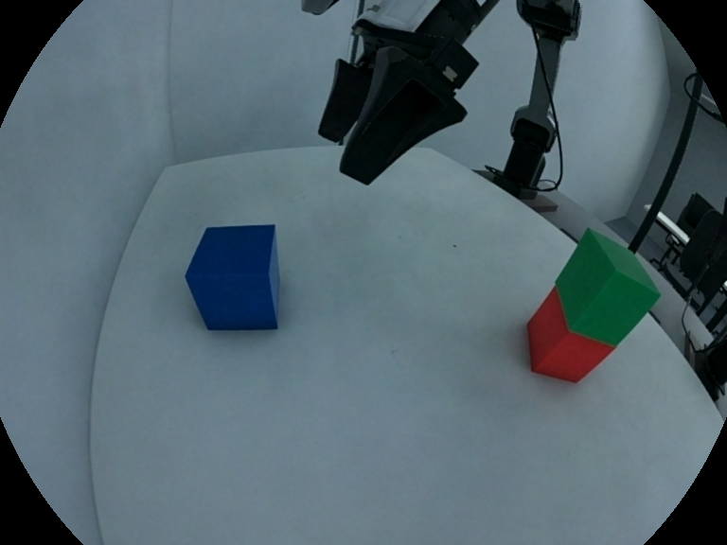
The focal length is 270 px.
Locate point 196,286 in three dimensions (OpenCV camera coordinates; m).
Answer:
(-0.095, 0.008, 0.133)

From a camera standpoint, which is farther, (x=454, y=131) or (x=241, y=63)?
(x=454, y=131)

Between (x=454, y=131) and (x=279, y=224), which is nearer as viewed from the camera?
(x=279, y=224)

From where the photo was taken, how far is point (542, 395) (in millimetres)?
149

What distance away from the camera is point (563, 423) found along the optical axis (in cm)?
13.1

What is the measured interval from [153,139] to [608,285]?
1.841 feet

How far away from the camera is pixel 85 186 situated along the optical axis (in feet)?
0.416

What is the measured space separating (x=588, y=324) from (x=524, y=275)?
0.139 metres

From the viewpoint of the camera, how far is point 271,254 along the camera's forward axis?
150 mm

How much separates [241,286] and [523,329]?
0.701 feet

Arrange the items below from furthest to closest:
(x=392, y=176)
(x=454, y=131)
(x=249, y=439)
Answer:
1. (x=454, y=131)
2. (x=392, y=176)
3. (x=249, y=439)

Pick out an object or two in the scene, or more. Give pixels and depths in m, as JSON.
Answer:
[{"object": "red cube", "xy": [550, 347], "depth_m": 0.150}, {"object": "blue cube", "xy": [247, 255], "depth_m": 0.146}, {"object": "green cube", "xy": [595, 281], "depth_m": 0.115}]

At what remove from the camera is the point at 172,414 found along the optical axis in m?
0.111

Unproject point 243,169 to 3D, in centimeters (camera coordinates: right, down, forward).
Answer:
(-18.7, -16.1, 37.3)

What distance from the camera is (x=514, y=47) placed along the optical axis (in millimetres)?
699

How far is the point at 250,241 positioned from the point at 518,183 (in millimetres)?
543

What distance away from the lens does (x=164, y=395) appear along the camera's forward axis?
117mm

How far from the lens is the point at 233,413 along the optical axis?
0.400 feet
